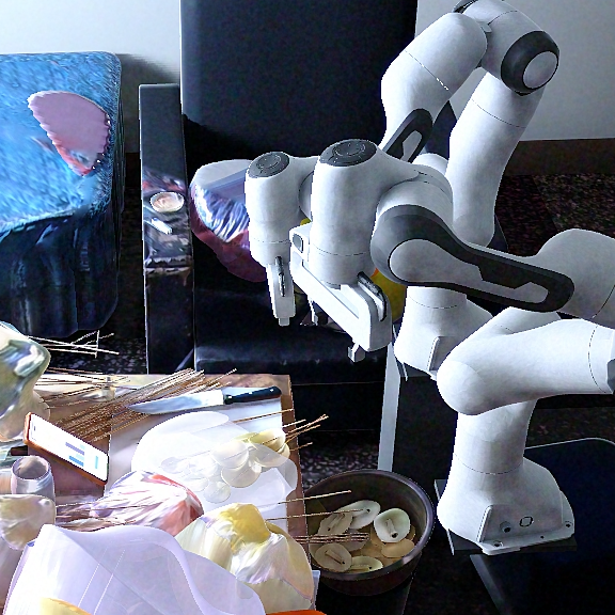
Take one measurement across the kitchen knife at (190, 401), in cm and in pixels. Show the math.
Physical span ≈ 17.2 cm
Opposite edges: (132, 411), (222, 396)
Apparent span = √((222 − 132)² + (411 − 396)²) = 91 px
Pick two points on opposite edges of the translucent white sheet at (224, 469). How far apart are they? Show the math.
Physical span ≈ 26.0 cm
Opposite edges: (153, 428), (279, 502)
Apparent span = √((279 − 153)² + (502 − 428)²) = 146 px
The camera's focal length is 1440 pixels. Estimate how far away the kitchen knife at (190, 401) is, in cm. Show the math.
Depth = focal length × physical span ÷ apparent span = 1440 × 17.2 ÷ 91 = 272.2 cm
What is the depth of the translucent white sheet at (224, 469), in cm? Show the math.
Depth = focal length × physical span ÷ apparent span = 1440 × 26.0 ÷ 146 = 256.4 cm
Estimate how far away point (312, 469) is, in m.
3.175
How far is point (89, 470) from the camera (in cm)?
248.5
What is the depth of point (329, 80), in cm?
332.7
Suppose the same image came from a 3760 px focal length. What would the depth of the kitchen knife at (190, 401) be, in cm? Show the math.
Depth = focal length × physical span ÷ apparent span = 3760 × 17.2 ÷ 91 = 710.7 cm
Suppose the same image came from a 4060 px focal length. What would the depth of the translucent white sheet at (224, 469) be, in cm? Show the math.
Depth = focal length × physical span ÷ apparent span = 4060 × 26.0 ÷ 146 = 723.0 cm
